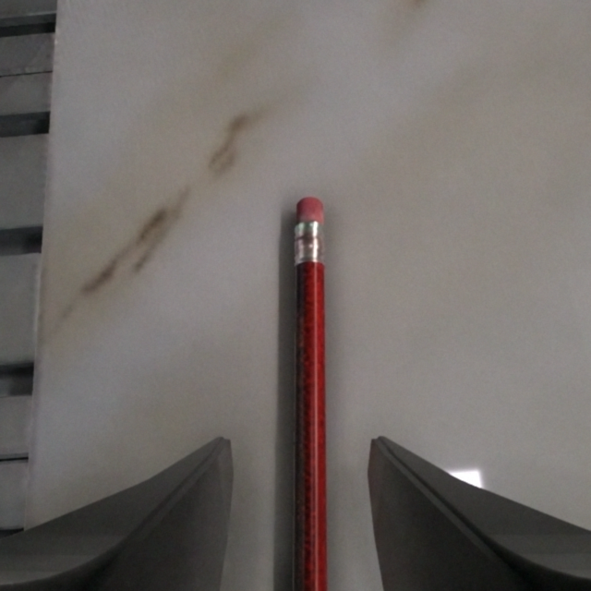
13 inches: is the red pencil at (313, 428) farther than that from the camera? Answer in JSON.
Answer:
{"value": false}
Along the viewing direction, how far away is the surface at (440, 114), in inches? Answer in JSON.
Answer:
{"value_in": 7.0}
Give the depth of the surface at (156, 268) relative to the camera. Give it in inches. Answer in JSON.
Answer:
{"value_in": 6.5}
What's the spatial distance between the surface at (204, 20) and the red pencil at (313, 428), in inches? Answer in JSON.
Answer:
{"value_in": 5.3}
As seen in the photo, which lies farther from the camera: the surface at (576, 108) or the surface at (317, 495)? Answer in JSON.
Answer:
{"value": "surface at (576, 108)"}
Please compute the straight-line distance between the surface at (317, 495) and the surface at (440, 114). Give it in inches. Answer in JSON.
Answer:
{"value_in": 4.4}
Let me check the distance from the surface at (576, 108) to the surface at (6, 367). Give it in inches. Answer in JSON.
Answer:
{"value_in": 6.9}
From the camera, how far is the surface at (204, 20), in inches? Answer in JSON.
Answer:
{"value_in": 7.7}
